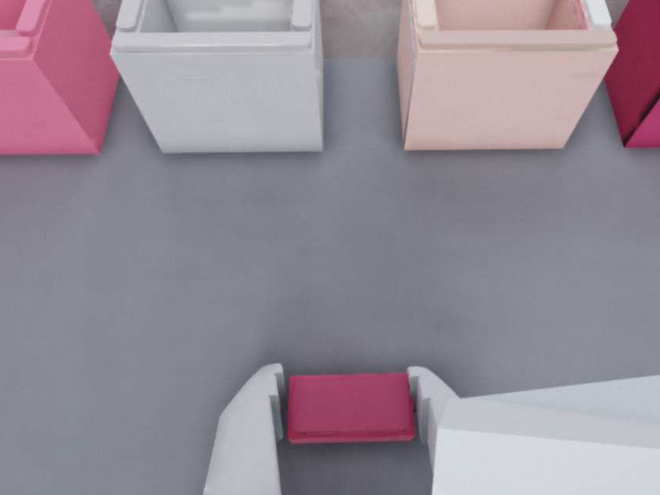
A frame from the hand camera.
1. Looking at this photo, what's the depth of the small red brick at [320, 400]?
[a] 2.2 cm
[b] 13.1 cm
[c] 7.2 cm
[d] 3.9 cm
b
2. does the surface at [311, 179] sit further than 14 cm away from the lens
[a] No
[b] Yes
b
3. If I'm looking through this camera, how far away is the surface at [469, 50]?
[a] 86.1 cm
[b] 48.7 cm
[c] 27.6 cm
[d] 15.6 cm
d
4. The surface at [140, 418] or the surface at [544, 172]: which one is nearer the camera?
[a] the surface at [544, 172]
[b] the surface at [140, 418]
b
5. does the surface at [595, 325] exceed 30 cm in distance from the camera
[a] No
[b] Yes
a
